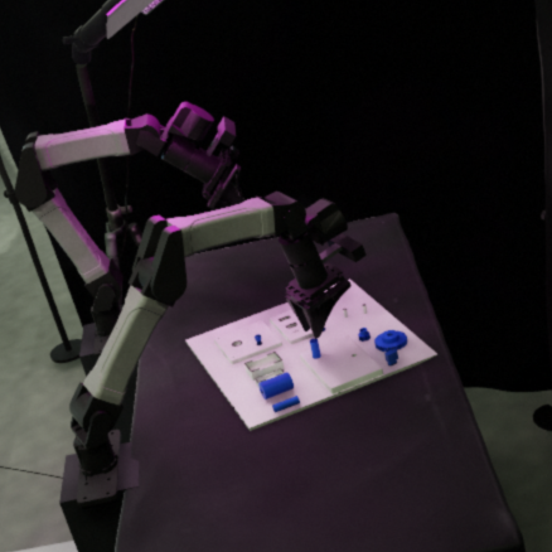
The z-distance from the camera to the point at [460, 322] is 3.12m.
How much farther the point at [516, 130] is than the point at [130, 300] from the camera: 0.93m.
Seen from the camera, the point at [479, 161] lies at a depth of 2.85m.
From where the picture was taken, the point at [19, 519] is about 3.05m away.
